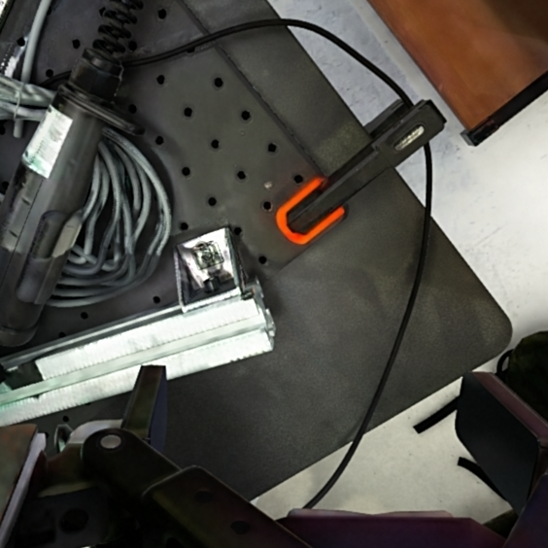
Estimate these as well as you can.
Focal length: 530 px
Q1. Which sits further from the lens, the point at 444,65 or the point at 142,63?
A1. the point at 444,65

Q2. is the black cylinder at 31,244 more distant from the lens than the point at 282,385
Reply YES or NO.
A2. NO

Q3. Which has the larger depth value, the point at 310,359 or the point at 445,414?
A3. the point at 445,414

